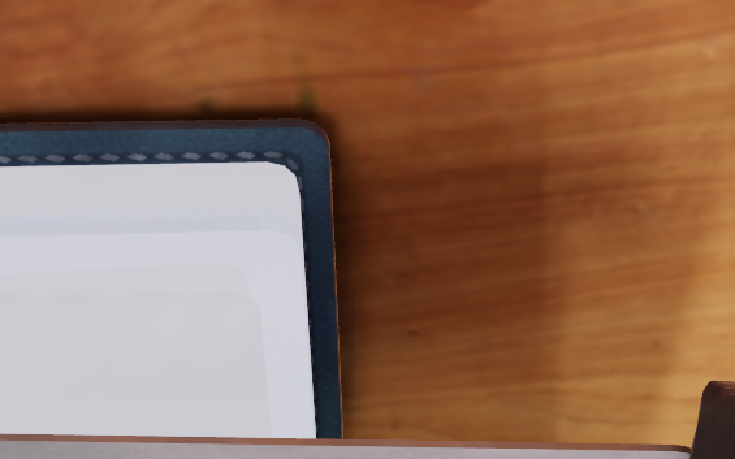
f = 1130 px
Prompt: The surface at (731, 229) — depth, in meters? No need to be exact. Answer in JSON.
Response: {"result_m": 0.14}

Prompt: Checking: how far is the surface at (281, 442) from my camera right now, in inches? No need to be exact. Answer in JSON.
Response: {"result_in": 4}

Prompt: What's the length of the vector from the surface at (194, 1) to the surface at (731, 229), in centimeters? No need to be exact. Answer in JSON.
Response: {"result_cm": 7}

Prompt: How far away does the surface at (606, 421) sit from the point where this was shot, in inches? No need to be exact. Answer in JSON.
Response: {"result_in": 6}

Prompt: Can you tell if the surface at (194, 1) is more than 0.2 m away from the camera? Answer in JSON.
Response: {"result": false}

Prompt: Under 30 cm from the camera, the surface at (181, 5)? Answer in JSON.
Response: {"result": true}

